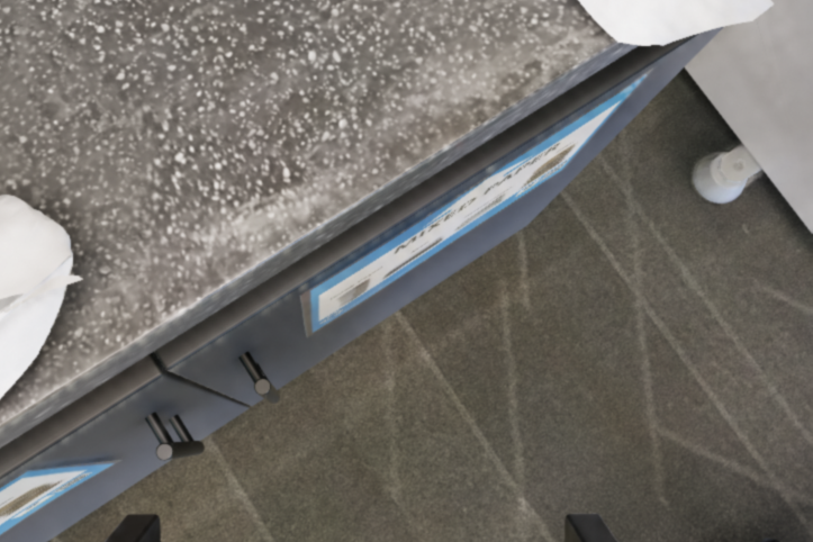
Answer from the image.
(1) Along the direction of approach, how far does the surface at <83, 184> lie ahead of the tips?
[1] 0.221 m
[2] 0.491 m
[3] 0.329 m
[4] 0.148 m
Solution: [4] 0.148 m
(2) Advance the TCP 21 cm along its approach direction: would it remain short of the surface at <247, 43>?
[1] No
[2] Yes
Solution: [1] No
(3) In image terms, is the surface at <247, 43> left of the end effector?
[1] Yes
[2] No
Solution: [1] Yes
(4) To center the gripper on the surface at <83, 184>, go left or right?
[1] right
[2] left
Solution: [2] left
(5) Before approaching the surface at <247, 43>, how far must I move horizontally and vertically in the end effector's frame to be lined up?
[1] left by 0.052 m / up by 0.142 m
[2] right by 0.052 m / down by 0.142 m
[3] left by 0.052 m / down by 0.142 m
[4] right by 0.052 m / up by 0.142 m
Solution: [1] left by 0.052 m / up by 0.142 m
